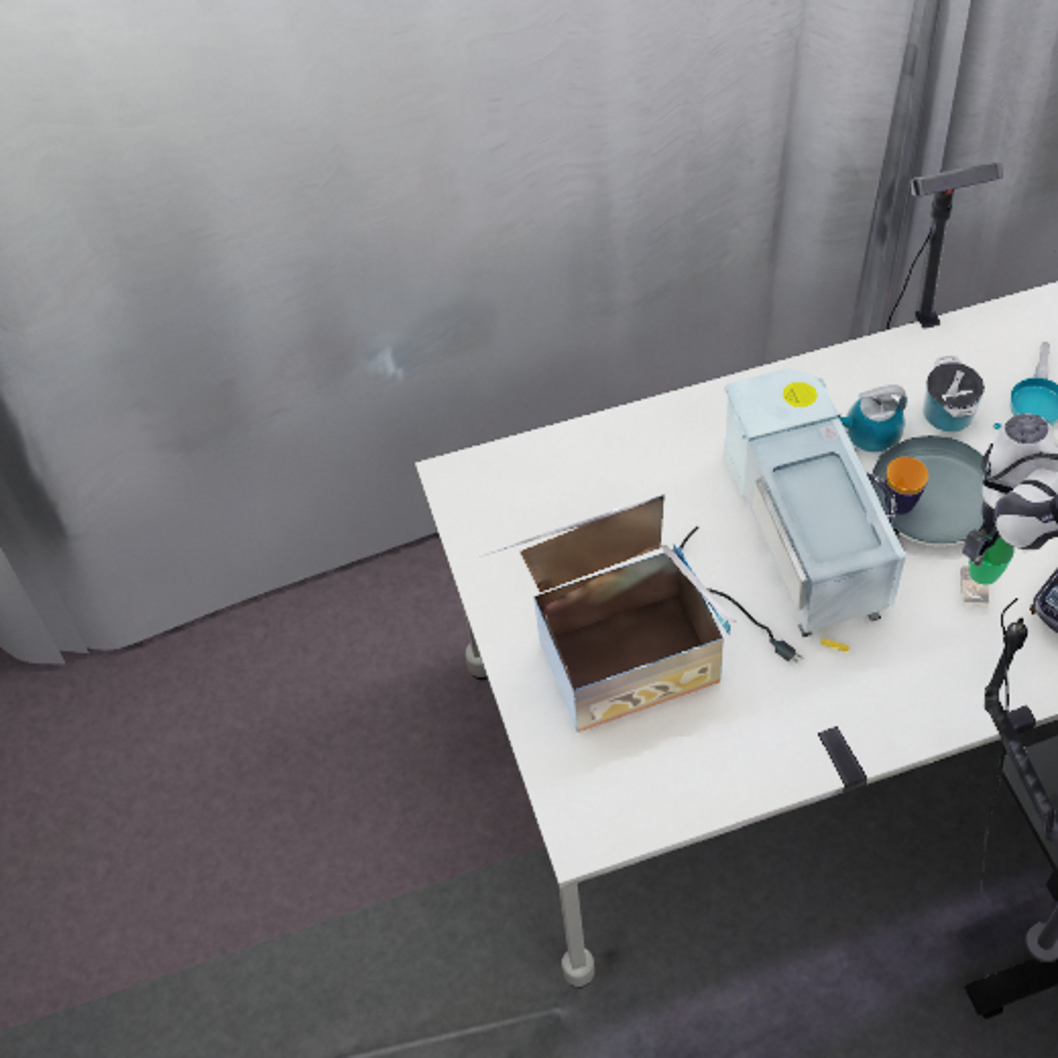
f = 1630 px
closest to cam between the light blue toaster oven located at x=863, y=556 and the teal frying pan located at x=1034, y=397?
Should be the light blue toaster oven.
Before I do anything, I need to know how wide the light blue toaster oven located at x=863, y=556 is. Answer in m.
My estimate is 0.22 meters.
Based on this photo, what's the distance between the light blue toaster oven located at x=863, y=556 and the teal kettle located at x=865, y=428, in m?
That's roughly 0.42 meters.
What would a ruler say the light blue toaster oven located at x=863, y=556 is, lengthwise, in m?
My estimate is 0.50 meters.
